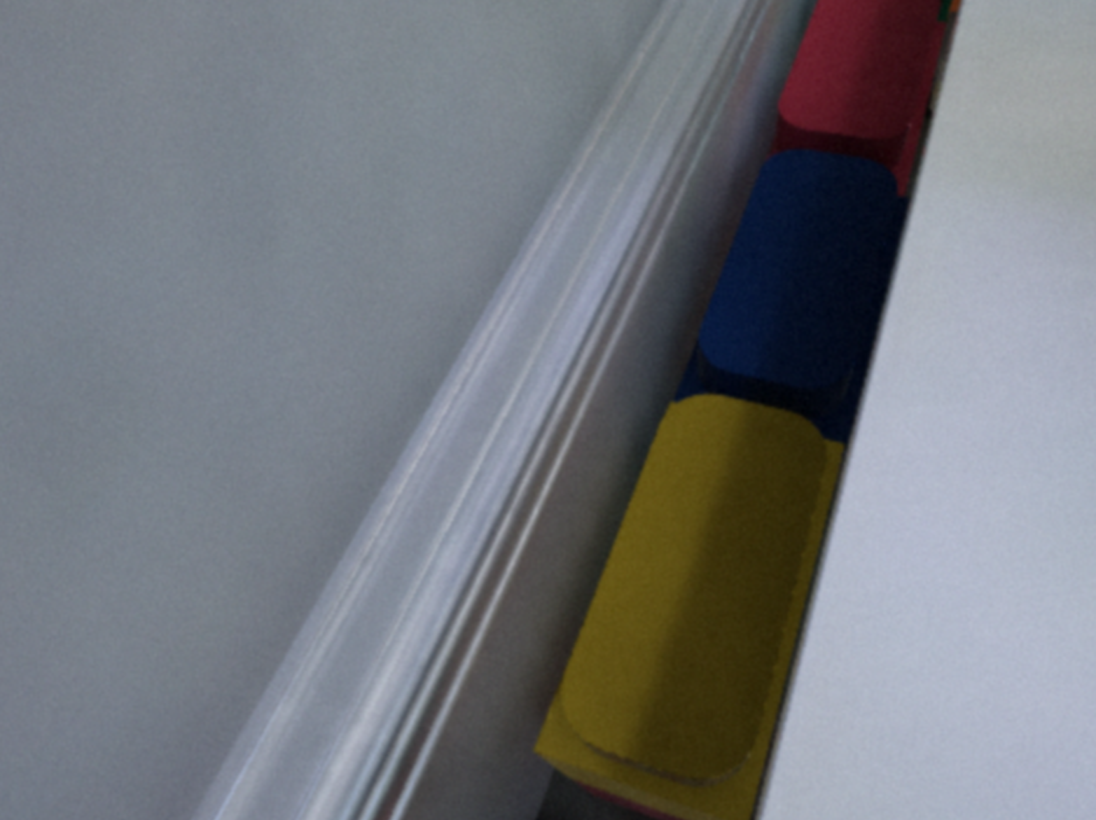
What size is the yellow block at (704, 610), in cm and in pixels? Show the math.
Physical size ≈ 29.8 cm
Endpoints: (635, 800), (778, 408)
Size in the image = √((778 − 635)² + (800 − 408)²) = 417 px
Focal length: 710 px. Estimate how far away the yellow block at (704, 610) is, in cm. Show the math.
Distance from the camera = focal length × physical size / size in the image = 710 × 29.8 / 417 = 50.7 cm
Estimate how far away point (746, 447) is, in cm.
53.2
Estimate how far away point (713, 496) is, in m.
0.515
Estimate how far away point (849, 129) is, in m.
0.693
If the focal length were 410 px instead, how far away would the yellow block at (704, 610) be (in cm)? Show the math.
Distance from the camera = focal length × physical size / size in the image = 410 × 29.8 / 417 = 29.3 cm
